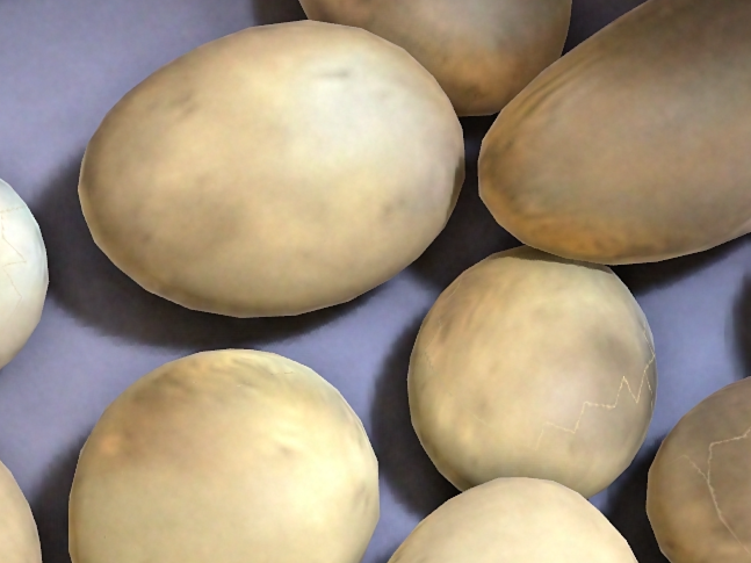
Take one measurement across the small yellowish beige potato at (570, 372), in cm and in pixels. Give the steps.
Physical size ≈ 3.2 cm
Edges: (409, 363), (658, 377)
Size in the image = √((658 − 409)² + (377 − 363)²) = 249 px
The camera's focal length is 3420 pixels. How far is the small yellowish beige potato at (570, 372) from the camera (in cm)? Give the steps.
Distance = focal length × physical size / size in the image = 3420 × 3.2 / 249 = 44.0 cm
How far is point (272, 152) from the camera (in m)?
0.44
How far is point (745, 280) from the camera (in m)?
0.46
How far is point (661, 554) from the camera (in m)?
0.45
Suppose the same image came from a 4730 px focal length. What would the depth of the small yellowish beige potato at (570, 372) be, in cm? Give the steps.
Distance = focal length × physical size / size in the image = 4730 × 3.2 / 249 = 60.8 cm
